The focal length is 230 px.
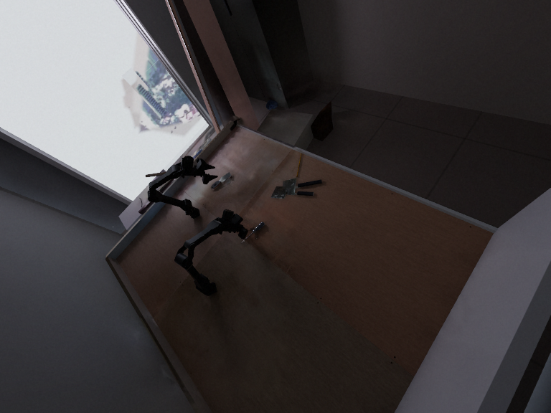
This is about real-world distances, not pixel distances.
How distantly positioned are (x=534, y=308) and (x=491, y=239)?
751 millimetres

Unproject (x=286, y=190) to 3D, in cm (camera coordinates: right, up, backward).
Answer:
(7.9, 11.4, -162.6)

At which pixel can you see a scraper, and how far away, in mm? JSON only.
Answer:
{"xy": [288, 186], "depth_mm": 1634}

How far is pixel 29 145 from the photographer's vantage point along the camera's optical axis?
1739mm

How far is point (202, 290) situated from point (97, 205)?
5.320ft

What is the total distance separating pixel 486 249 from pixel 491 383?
0.805m

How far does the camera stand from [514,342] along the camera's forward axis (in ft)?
1.627

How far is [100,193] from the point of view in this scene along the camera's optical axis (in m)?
2.192

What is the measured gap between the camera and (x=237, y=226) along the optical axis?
4.687 feet

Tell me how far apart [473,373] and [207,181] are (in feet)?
4.611

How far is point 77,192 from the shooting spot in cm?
205.6

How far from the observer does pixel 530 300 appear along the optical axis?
518 millimetres

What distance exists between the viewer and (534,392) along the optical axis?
3.500 ft

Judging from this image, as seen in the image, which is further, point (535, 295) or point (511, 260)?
point (511, 260)

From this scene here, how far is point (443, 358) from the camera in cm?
79.5

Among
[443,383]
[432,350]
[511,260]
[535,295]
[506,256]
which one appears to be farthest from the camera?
[432,350]

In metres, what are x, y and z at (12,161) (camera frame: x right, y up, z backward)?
(-1.920, 0.327, -1.676)

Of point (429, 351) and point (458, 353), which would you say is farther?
point (429, 351)
